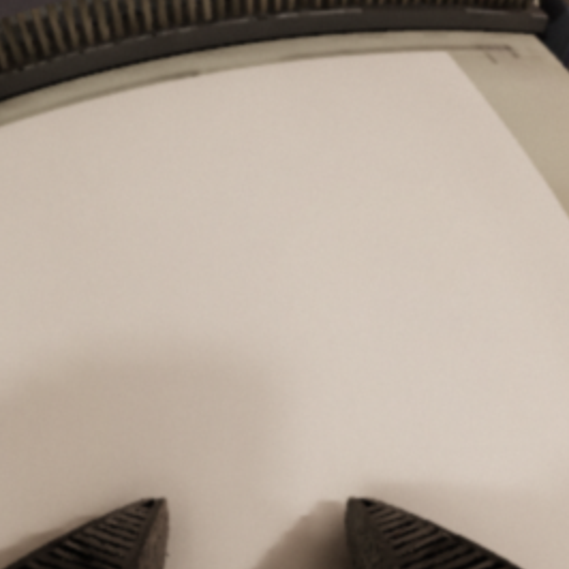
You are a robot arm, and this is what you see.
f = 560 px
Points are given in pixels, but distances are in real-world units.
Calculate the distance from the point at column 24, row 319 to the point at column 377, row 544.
About 11.8 centimeters
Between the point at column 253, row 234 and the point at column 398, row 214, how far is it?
About 4.9 centimeters
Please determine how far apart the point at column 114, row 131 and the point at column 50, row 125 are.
About 2.8 centimeters
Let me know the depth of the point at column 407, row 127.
About 20.9 centimeters
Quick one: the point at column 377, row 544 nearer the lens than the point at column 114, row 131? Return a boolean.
True
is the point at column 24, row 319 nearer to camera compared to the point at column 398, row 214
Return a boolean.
True
